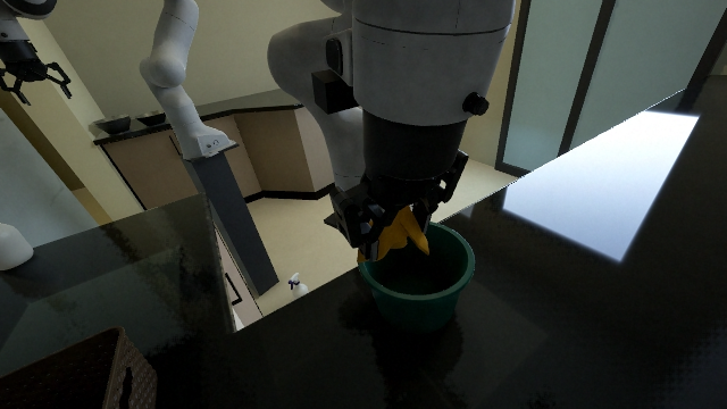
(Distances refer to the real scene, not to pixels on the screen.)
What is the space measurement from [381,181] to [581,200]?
628 millimetres

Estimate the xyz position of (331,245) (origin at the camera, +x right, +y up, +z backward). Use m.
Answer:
(-0.231, -0.296, -1.890)

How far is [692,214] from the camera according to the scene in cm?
52.6

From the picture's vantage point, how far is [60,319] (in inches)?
19.56

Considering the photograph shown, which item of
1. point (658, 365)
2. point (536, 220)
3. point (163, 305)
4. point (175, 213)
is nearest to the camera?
point (658, 365)

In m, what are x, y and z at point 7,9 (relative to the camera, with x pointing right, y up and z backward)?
(-0.970, 0.531, -0.721)

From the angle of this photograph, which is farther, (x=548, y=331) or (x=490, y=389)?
(x=548, y=331)

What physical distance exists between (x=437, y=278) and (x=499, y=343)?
0.130 meters

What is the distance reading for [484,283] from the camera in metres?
0.449

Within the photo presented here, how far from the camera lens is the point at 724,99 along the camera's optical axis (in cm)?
101.4

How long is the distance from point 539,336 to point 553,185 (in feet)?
1.471

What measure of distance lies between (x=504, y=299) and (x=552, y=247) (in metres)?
0.169

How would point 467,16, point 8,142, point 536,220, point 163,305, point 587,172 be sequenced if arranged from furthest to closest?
point 8,142
point 587,172
point 536,220
point 163,305
point 467,16

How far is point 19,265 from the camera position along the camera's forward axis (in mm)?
663

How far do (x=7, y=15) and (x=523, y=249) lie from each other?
141.9 cm

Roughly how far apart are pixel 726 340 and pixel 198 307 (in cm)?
77.4

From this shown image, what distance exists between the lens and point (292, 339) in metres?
0.407

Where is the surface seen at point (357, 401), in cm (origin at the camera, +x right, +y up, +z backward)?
(-0.8, -24.4, -32.8)

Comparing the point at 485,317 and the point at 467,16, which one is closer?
the point at 467,16

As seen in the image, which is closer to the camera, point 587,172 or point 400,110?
point 400,110

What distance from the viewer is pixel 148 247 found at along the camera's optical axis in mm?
660

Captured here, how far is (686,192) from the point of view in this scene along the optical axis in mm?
583

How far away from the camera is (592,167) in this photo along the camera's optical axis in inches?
28.26
